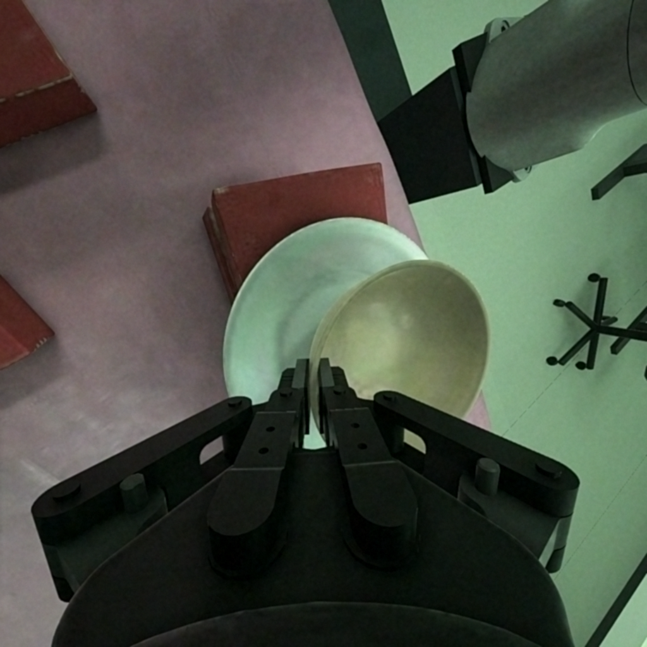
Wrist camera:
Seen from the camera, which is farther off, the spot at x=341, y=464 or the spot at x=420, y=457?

spot at x=420, y=457

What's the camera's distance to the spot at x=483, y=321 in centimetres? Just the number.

17.1

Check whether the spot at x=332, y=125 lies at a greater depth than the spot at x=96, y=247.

yes

